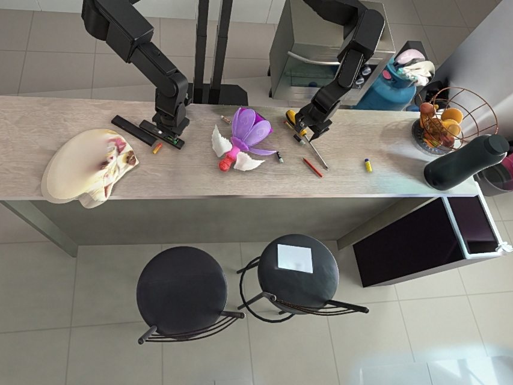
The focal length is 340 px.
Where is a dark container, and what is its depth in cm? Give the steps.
Position in the image: (440, 169)
Endpoints: (459, 147), (473, 174)
Span in pixels = √((473 − 459)² + (174 − 147)²) = 30 px
Physical span ≈ 9.7 cm
Distance from the camera = focal length × physical span / span in pixels = 340 × 9.7 / 30 = 109.9 cm
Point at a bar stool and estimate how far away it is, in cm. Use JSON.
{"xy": [287, 285], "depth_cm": 133.4}
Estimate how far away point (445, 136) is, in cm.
121.6
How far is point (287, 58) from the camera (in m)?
2.035
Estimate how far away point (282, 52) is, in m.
2.146
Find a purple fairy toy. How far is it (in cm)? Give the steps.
Position in the image: (252, 124)
Endpoints: (213, 149), (272, 129)
Span in pixels = √((272 − 213)² + (149 − 129)²) = 62 px
Physical span ≈ 20.5 cm
Distance from the camera = focal length × physical span / span in pixels = 340 × 20.5 / 62 = 112.4 cm
